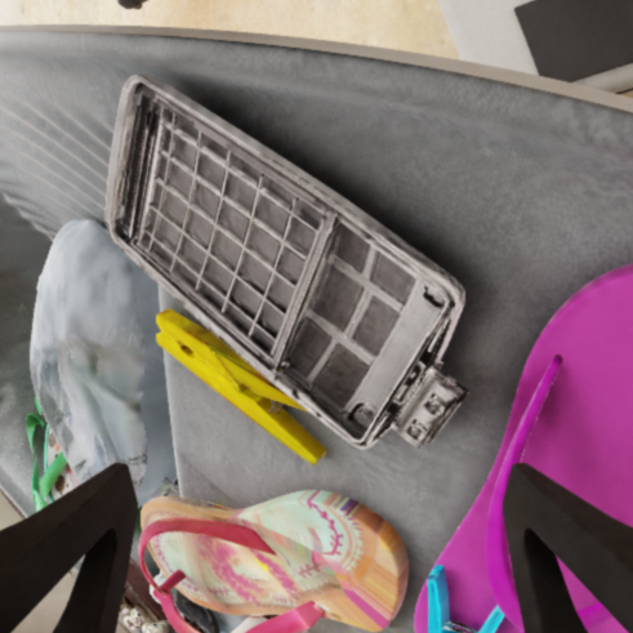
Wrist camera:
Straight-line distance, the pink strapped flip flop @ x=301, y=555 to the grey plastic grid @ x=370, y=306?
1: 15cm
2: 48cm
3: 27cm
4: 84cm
1: 15cm
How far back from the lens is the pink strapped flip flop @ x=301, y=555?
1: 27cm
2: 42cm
1: 27cm
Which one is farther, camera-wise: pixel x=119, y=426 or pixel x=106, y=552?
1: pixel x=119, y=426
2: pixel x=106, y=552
1: pixel x=119, y=426
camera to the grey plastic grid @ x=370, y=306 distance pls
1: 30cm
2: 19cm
2: 19cm
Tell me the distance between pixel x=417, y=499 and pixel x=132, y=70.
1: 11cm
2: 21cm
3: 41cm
2: 21cm
